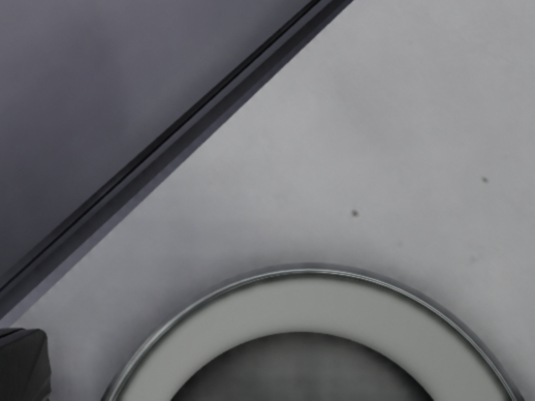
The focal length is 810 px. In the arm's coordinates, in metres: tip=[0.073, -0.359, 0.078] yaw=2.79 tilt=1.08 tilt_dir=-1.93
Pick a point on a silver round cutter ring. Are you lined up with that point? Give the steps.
Silver round cutter ring: pixel (297, 295)
Going straight down, the gripper lands at: (304, 377)
Error right in the picture ≈ -0.002 m
Error up in the picture ≈ 0.008 m
Picture right, in the arm's axes = (cos(yaw), sin(yaw)) = (cos(2.79), sin(2.79)) = (-0.939, 0.344)
Picture up, in the arm's axes = (-sin(yaw), cos(yaw)) = (-0.344, -0.939)
Move = error right × picture right + error up × picture up = -0.002 × (-0.939, 0.344) + 0.008 × (-0.344, -0.939) = (-0.001, -0.008) m
Goal = tip + move = (0.073, -0.359) + (-0.001, -0.008) = (0.072, -0.367) m
Length of the move = √((-0.001)² + (-0.008)²) = 0.008 m
Lined up (within 0.02 m)? 0.008 < 0.02, so yes
